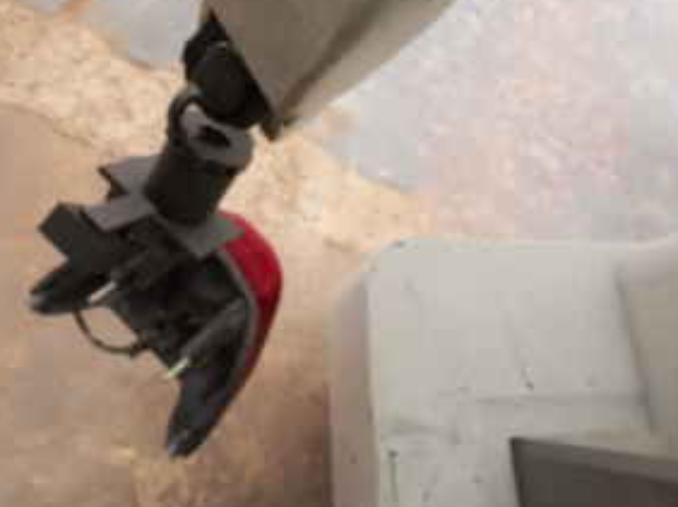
The image puts the spot at 330,277 at a depth of 0.698 m.
The real-world distance between the spot at 482,299 and the spot at 390,404 is approximately 0.138 m.
The camera sees the spot at 482,299 at a depth of 0.454 m.
